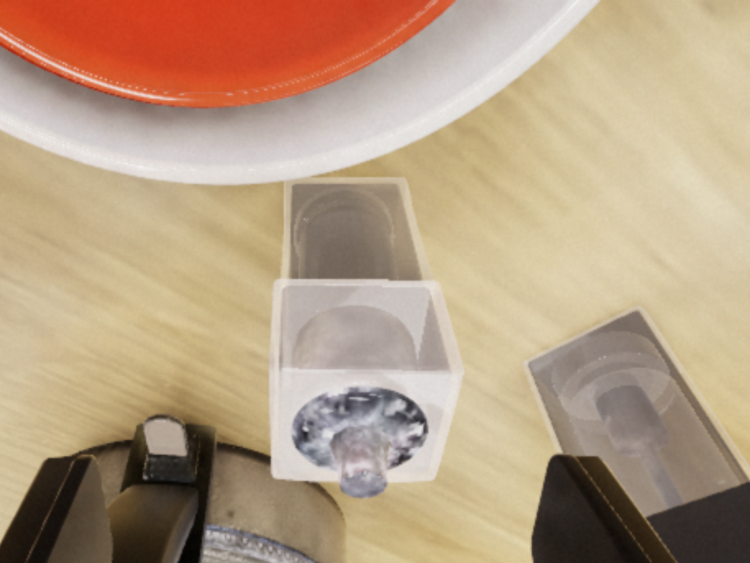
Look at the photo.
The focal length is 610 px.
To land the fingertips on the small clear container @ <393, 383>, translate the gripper 1 cm to the right, 0 cm up and 2 cm forward.
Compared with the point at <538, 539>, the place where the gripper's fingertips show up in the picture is higher.
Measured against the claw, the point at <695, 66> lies right.
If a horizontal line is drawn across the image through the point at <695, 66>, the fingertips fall below it.
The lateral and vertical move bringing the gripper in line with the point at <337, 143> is 0 cm to the right and 5 cm up.
